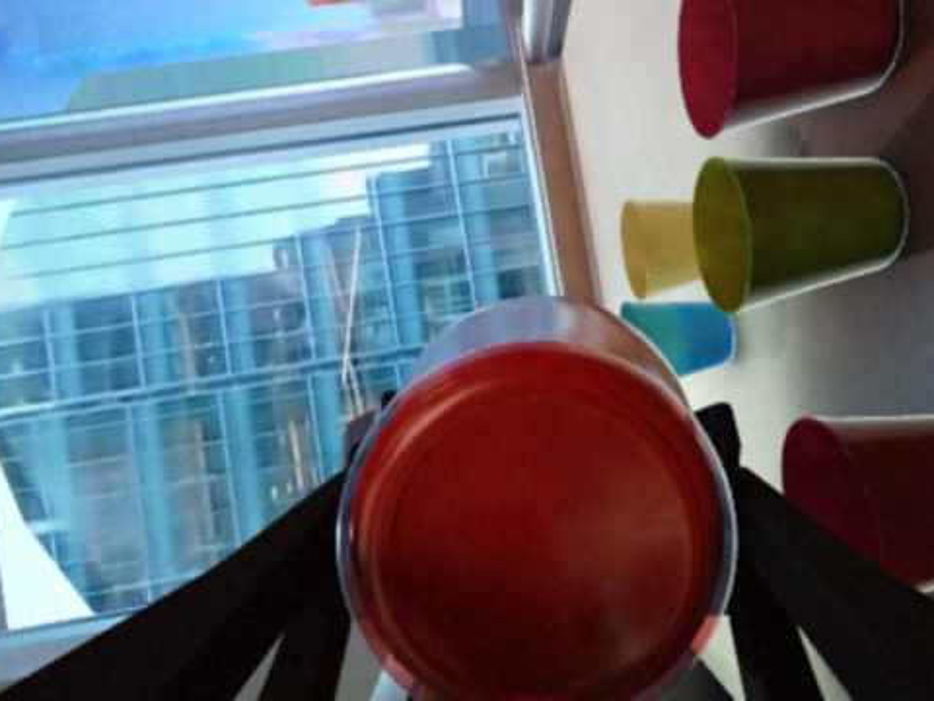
From the fingertips, the distance to the green cup at (746,234) comes to 292 millimetres.
